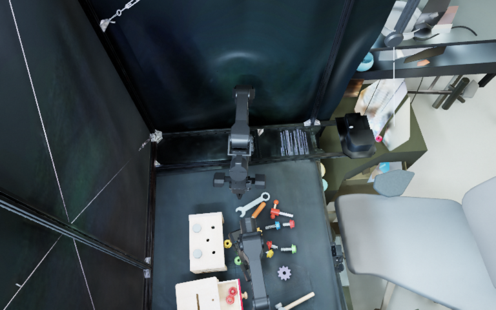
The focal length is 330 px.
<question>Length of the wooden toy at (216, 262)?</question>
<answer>0.2 m</answer>
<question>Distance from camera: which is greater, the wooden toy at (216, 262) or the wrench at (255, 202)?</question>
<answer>the wrench</answer>
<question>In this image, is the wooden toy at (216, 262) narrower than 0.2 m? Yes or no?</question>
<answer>yes</answer>
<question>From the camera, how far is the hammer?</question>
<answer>1.2 m</answer>
